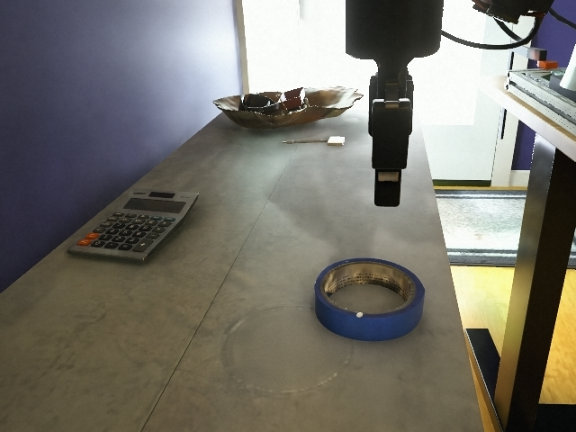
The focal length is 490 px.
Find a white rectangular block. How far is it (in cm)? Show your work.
Location: (340, 139)
Edge pixels: (286, 141), (344, 141)
Size in pixels = 344 - 286 = 58 px
Actual size ~ 10.5 cm
Distance = focal length * actual size / size in pixels = 490 * 10.5 / 58 = 88.7 cm
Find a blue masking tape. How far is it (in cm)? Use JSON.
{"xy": [384, 269], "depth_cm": 45.9}
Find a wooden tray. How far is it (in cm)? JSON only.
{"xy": [328, 104], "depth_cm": 103.4}
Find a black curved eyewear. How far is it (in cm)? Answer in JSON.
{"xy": [252, 100], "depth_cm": 102.3}
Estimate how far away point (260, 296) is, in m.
0.46
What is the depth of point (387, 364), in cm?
37.4
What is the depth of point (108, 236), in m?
0.56
